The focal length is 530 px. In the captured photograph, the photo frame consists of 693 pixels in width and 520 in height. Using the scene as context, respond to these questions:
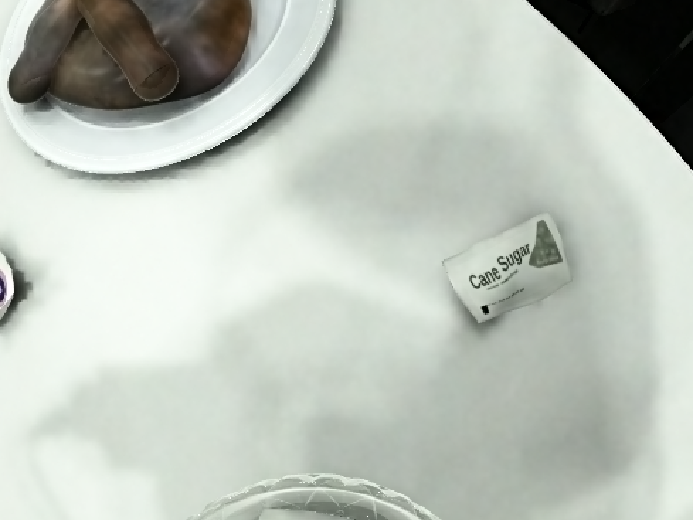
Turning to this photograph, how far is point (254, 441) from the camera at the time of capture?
21.1 centimetres

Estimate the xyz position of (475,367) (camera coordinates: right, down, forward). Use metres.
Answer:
(0.054, 0.045, 0.215)

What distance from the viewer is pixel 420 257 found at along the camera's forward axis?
0.225m

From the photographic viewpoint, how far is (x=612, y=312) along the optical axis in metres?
0.219

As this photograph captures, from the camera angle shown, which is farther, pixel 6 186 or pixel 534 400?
pixel 6 186

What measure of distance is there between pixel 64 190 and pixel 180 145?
6.7cm

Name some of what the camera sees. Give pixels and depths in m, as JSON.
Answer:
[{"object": "dark brown bread", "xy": [125, 55], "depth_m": 0.205}]

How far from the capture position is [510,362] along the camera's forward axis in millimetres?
216

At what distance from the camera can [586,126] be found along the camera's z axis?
237 millimetres

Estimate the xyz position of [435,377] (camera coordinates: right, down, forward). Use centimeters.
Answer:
(3.7, 4.9, 21.5)

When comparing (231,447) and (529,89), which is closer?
(231,447)

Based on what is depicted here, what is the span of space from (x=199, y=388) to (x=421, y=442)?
3.78 inches

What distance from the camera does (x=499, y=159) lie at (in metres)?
0.234

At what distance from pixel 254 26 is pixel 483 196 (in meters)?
0.141

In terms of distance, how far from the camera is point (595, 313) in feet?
0.718

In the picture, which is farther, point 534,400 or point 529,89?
point 529,89

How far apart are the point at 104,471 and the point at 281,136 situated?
17.1cm

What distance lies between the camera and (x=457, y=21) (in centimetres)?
25.0
